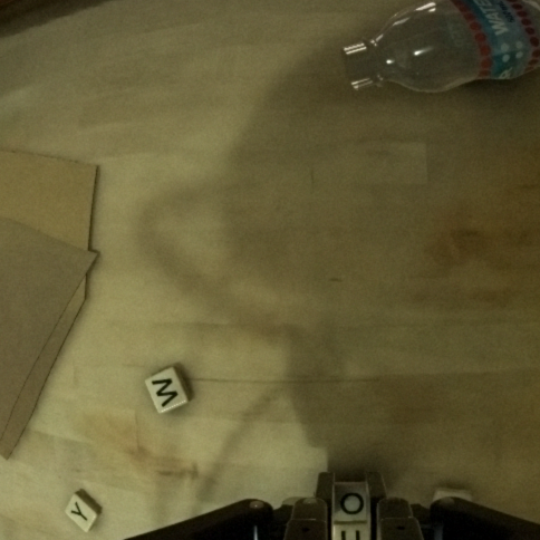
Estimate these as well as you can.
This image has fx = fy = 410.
Which has more distance from the camera: the surface at <124, 220> or the clear bottle at pixel <412, 59>?
Answer:
the surface at <124, 220>
Depth estimate for the brown paper at pixel <18, 321>, please. Use inches.
Answer:
8.7 inches
What's the straight distance from the brown paper at pixel <18, 321> over to the surface at <260, 285>, in inches?
Answer:
6.1 inches
